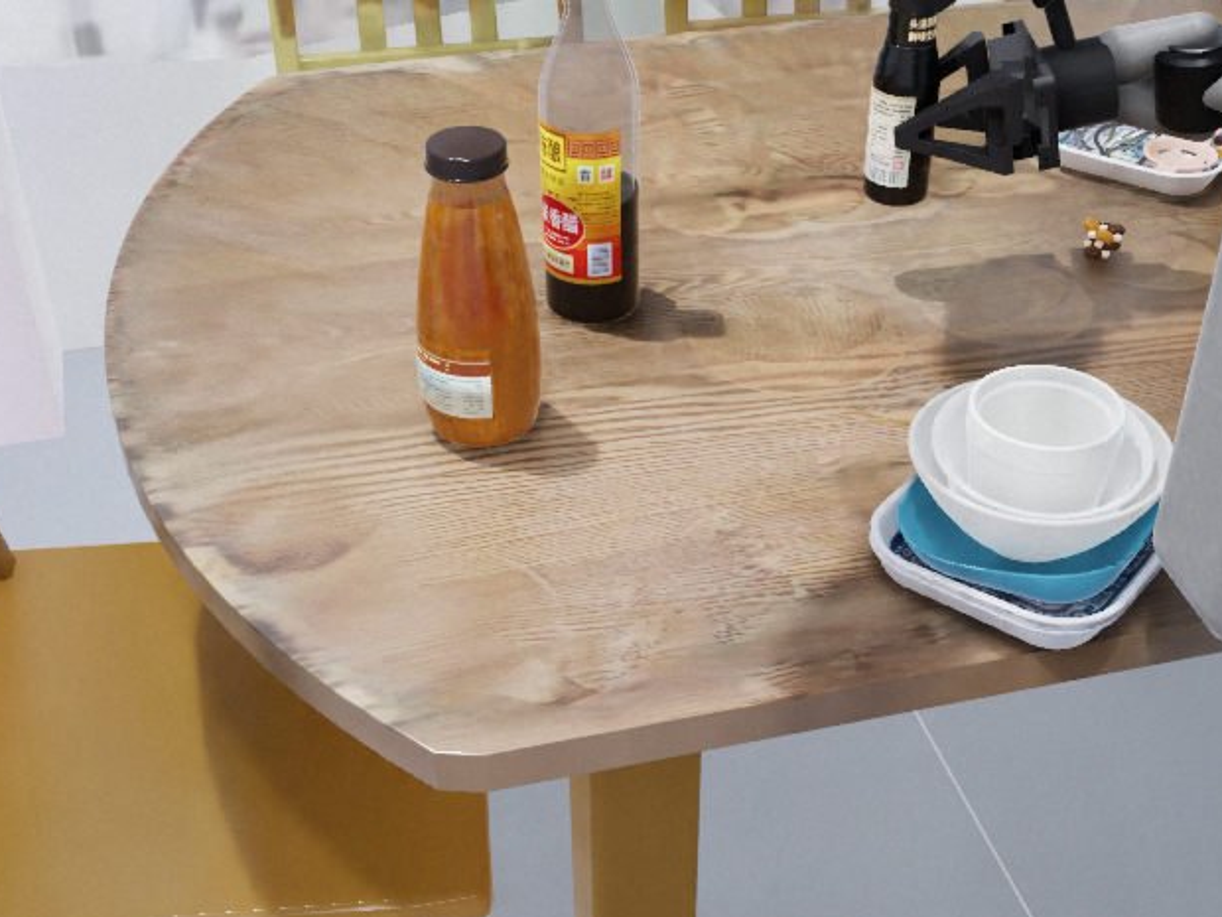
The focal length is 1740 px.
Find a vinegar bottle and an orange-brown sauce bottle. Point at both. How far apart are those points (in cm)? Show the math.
Vinegar bottle: at (606, 89), depth: about 108.0 cm
Orange-brown sauce bottle: at (477, 391), depth: about 103.6 cm
Offset in the image plane: about 20.6 cm
Depth offset = 108.0 - 103.6 = 4.4 cm
Distance = sqrt(offset in the image plane^2 + depth offset^2) = sqrt(20.6^2 + 4.4^2) = 21.1 cm
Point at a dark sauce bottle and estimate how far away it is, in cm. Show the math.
Pixel: (917, 71)
Opposite edges: (871, 99), (930, 106)
Span in pixels = sqrt((930 - 871)^2 + (106 - 99)^2) = 59 px
Actual span: about 3.9 cm
Distance = focal length * actual span / span in pixels = 1740 * 3.9 / 59 = 115.0 cm
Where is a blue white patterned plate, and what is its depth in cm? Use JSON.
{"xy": [939, 590], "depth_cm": 93.1}
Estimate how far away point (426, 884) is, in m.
1.168
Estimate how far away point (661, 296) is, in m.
1.216
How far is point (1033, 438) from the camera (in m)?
0.983
